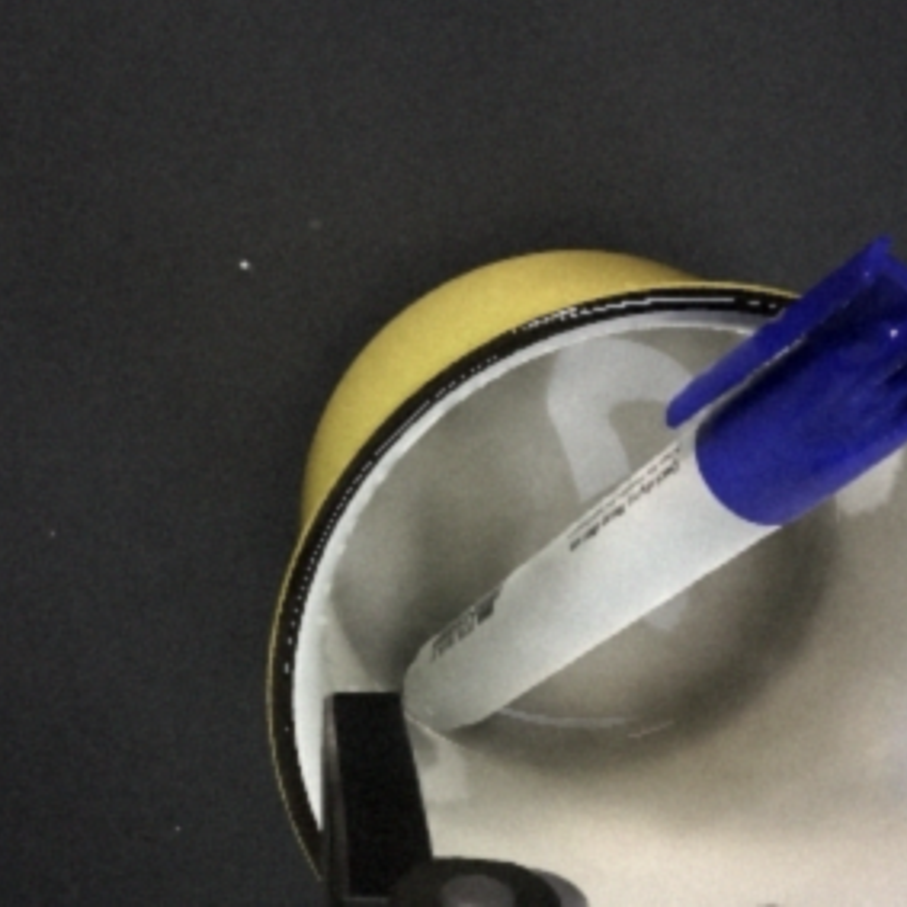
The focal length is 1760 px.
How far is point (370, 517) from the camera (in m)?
0.281
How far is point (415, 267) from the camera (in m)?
0.283
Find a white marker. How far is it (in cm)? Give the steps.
Pixel: (546, 629)
Edges: (543, 548), (607, 637)
Apparent span = √((607 - 543)² + (637 - 548)²) = 110 px
True span ≈ 1.4 cm
Distance = focal length × true span / apparent span = 1760 × 1.4 / 110 = 22.4 cm
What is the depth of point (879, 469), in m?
0.247
